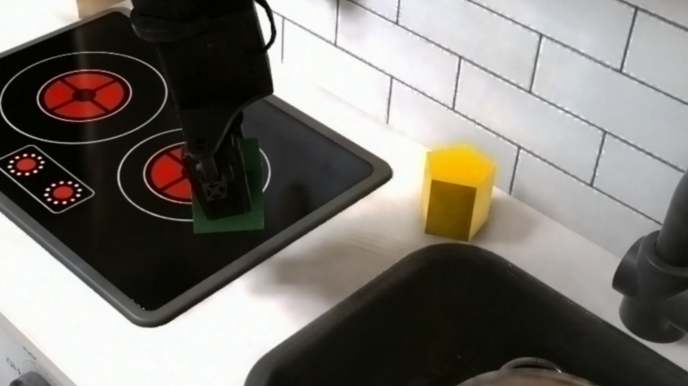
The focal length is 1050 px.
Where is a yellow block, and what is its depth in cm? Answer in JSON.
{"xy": [448, 187], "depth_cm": 57.6}
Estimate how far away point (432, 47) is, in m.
0.622
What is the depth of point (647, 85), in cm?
52.6
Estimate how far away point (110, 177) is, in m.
0.625
